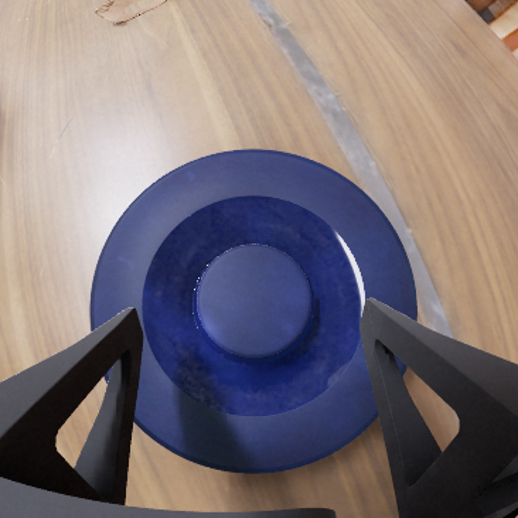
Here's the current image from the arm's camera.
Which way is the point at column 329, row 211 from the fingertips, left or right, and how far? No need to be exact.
4 centimeters to the right
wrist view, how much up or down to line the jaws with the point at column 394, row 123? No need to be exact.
4 centimeters up
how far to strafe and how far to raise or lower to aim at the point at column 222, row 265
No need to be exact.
1 centimeter to the left, 1 centimeter up
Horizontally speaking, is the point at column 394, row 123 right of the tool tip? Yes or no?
Yes
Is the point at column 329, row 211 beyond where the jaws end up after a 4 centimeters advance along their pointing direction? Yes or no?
Yes
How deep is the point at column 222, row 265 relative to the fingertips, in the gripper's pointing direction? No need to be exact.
3 centimeters
